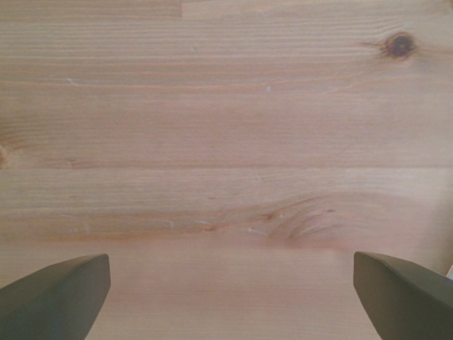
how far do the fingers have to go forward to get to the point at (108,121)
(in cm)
Approx. 11.3 centimeters.
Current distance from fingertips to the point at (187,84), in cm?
Approx. 13.9 centimeters.
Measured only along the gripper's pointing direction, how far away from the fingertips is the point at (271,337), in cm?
Approx. 9.4 centimeters.
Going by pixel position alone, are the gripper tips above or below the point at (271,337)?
Above.
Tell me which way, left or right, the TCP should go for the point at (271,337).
Right.
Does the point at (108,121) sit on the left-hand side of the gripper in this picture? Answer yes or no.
Yes.
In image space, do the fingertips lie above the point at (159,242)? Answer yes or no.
No.
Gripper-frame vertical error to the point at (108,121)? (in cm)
Up 5.3 centimeters.
